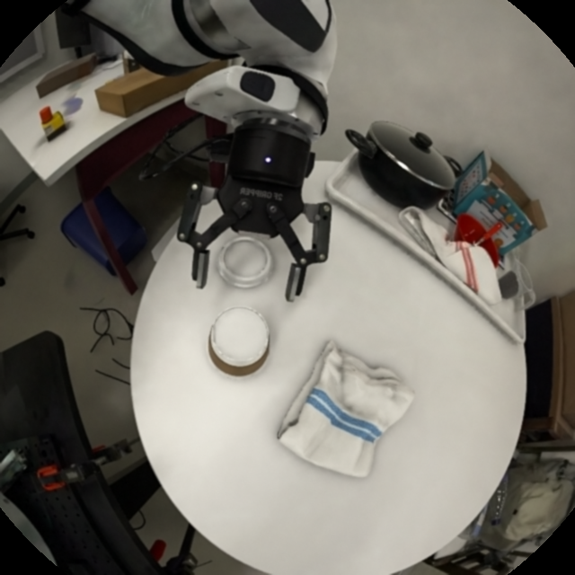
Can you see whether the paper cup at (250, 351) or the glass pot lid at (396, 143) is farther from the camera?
The glass pot lid.

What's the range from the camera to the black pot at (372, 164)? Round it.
Approximately 0.47 metres.

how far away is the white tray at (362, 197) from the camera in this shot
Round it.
Approximately 0.51 metres.

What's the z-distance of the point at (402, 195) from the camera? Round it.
Approximately 0.47 metres.

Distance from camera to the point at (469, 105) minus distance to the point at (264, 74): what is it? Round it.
Approximately 0.30 metres.

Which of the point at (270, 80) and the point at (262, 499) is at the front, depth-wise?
The point at (270, 80).

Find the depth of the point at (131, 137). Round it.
Approximately 0.57 metres.

